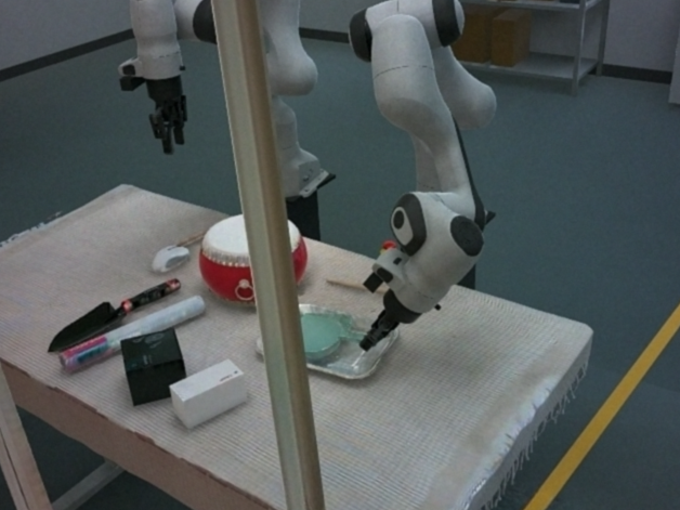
Prompt: Relative to the camera, is the white computer mouse at (x=165, y=262) nearer than the black box at (x=155, y=376)?
Response: No.

Prompt: Relative to the camera, is the spot at pixel (x=164, y=339) nearer than the spot at pixel (x=486, y=102)?
Response: Yes.

Prompt: Relative to the camera, is the spot at pixel (x=204, y=275) nearer than the white box at (x=198, y=393)?
Response: No.

Prompt: Relative to the camera, is the spot at pixel (x=117, y=318) nearer than the spot at pixel (x=210, y=376)?
Response: No.

Prompt: Relative to the camera, is the spot at pixel (x=240, y=223) nearer than the spot at pixel (x=196, y=423)?
Response: No.

Prompt: The black box at (x=155, y=376) to the spot at pixel (x=486, y=102), how far? Round it.
Response: 0.9 m.

Prompt: What is the Euclidean distance between the white computer mouse at (x=165, y=262) and the white box at (x=198, y=393)? Round it.
Response: 0.6 m.

